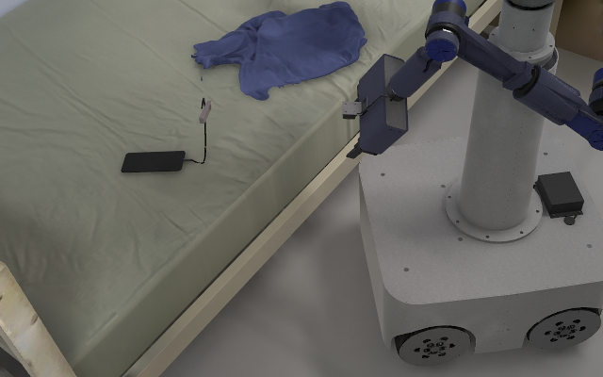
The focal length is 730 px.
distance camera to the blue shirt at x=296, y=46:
2.15 m
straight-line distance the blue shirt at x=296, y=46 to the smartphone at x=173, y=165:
0.56 m
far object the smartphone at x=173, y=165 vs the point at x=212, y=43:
the point at x=212, y=43
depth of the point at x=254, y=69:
2.08 m
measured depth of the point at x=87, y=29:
2.31 m
